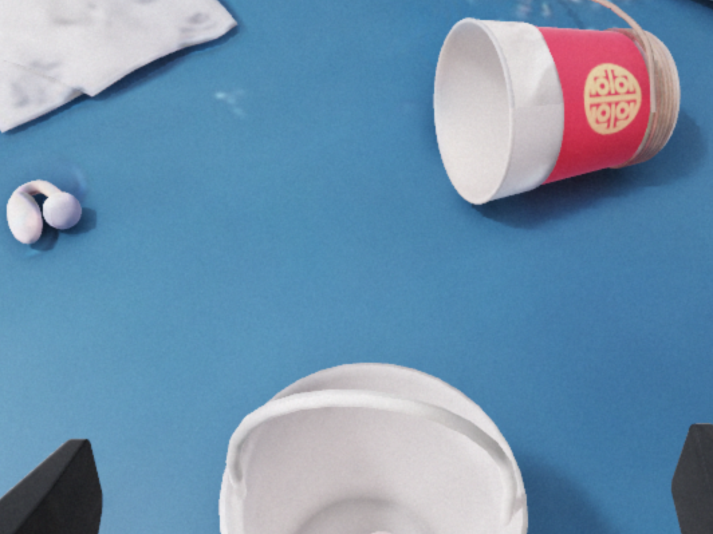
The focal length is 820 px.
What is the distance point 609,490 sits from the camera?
0.283 meters

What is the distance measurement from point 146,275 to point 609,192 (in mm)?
200

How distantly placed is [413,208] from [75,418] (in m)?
0.160

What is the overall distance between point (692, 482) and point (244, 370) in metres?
0.207

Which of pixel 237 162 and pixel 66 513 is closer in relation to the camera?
pixel 66 513

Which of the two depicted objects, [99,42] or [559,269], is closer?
[559,269]

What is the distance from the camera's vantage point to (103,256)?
33.5cm

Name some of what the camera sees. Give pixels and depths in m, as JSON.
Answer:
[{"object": "earbud", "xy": [58, 217], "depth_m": 0.331}, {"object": "brown cord", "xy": [650, 56], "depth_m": 0.313}, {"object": "red paper cup", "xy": [562, 119], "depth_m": 0.311}]

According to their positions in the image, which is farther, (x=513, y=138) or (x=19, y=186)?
(x=19, y=186)

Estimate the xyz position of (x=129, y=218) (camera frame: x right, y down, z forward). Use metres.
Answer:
(-0.096, -0.020, 0.346)

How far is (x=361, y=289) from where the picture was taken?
1.076 feet

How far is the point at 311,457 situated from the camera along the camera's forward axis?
24.4cm

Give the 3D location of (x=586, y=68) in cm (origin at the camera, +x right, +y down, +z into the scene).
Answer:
(8.7, -7.5, 31.6)

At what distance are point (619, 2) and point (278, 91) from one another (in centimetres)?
18.8

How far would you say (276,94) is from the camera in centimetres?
39.1

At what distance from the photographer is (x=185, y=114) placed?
38.2 cm

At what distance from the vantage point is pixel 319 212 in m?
0.350

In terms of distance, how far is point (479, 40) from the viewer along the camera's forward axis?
34.9cm
